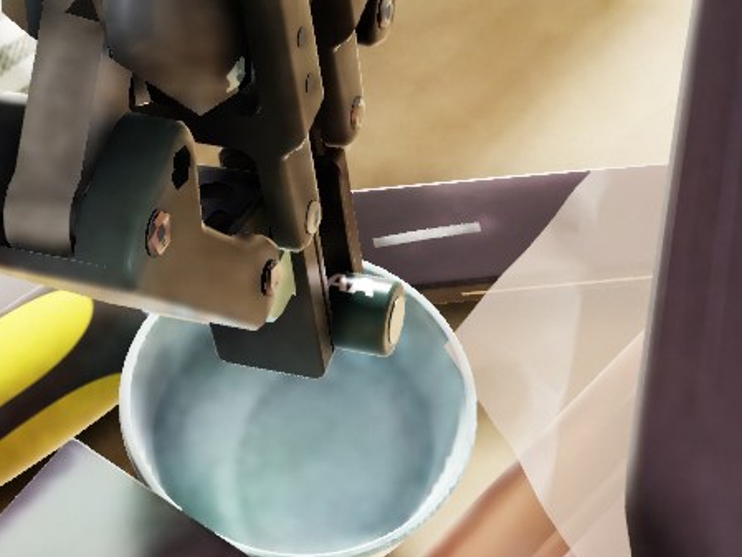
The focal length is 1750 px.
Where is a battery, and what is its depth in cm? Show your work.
Location: (369, 308)
Edges: (353, 351), (367, 274)
Size in the image = √((367 - 353)² + (351 - 274)²) = 78 px
Actual size ≈ 1.4 cm
Depth = focal length × actual size / size in the image = 1750 × 1.4 / 78 = 31.4 cm
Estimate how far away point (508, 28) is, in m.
0.435
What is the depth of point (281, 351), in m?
0.317
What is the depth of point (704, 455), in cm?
18.6
